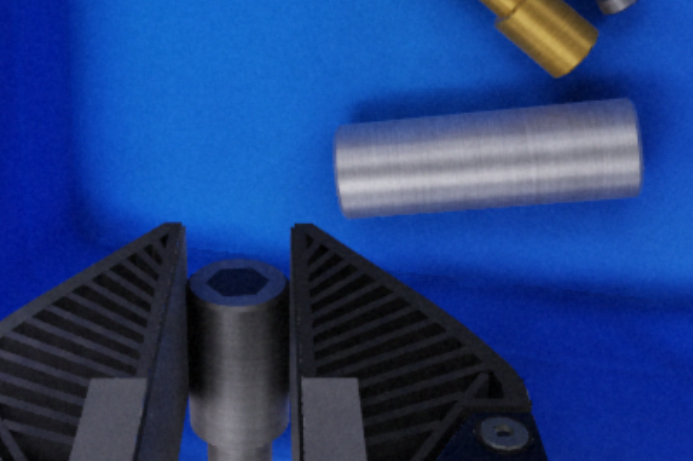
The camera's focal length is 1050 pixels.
Q: how far left or right do the fingers have to go to be in line with the short metal cylinder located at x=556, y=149
Use a full sentence.
A: Measured sideways from the fingers, the position of the short metal cylinder is 2.8 inches to the right.
Q: fingertips to the short metal cylinder, forward component along the approach axis only? Use a full sentence.
A: For the fingertips to be even with the short metal cylinder, the arm must advance 3.6 inches.
